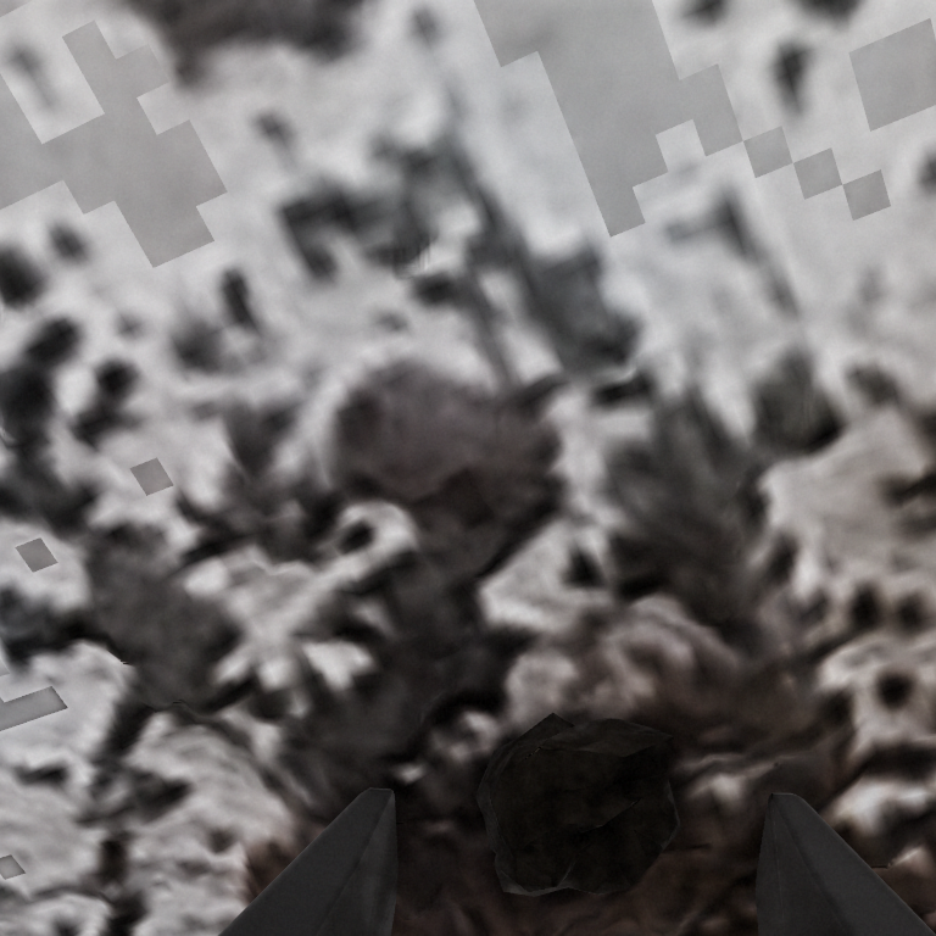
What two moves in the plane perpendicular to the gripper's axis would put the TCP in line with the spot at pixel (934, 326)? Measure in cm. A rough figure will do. right 3 centimetres and up 5 centimetres
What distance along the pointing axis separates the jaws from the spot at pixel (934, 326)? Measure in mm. about 8 millimetres
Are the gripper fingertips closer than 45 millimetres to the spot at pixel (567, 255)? no
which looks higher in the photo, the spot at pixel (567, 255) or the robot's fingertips the spot at pixel (567, 255)
